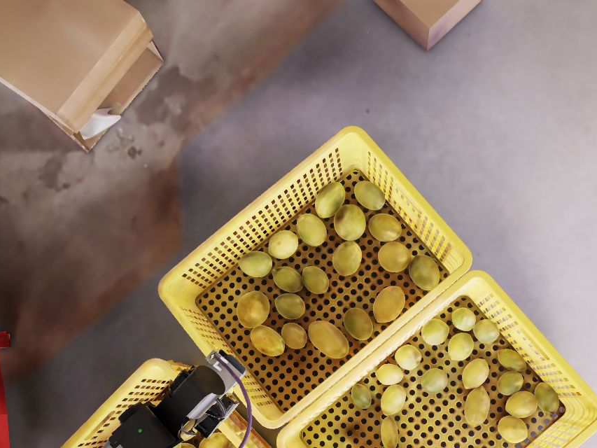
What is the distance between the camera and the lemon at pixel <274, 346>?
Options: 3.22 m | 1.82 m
1.82 m
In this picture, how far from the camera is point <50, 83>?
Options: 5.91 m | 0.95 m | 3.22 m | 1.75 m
1.75 m
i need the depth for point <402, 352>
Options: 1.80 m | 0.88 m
1.80 m
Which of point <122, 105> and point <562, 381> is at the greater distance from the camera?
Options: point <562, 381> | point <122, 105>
point <122, 105>
